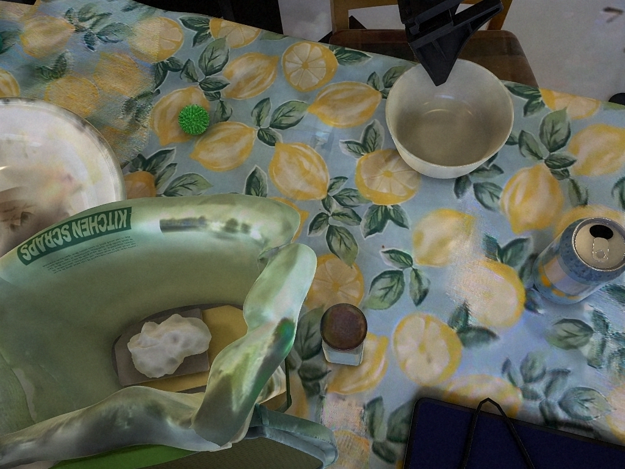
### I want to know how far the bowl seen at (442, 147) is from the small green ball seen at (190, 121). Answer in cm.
Around 31.4 centimeters

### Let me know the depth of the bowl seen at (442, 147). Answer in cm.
Around 73.3 centimeters

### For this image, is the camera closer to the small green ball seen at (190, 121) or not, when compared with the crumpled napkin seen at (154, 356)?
Nope

